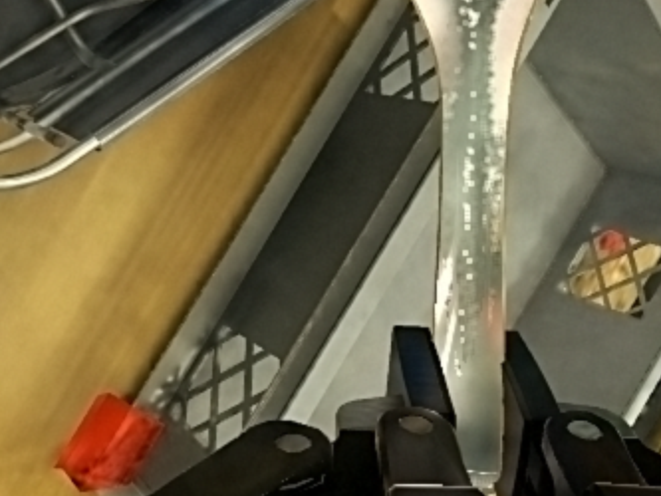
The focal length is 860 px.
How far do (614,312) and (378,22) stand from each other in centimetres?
27.9

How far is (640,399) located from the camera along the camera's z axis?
0.59m

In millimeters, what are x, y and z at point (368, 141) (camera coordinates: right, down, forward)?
(20, -55, 471)

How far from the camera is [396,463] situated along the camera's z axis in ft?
0.37

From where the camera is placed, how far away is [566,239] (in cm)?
67.7

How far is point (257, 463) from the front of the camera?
0.11m

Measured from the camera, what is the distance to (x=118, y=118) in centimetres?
30.2

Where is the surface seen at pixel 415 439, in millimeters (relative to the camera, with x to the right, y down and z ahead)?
(12, 27, 119)

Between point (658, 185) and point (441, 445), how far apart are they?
1.918ft

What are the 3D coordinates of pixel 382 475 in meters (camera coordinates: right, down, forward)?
(0.007, 0.031, 0.113)

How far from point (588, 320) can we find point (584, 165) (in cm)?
12.2

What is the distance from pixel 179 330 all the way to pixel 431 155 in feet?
0.54

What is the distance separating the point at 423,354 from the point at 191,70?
0.19m

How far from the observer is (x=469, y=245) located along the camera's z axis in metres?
0.17

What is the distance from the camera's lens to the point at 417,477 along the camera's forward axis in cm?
11.0

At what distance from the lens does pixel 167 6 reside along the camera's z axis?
0.39m

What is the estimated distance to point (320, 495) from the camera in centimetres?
11.6
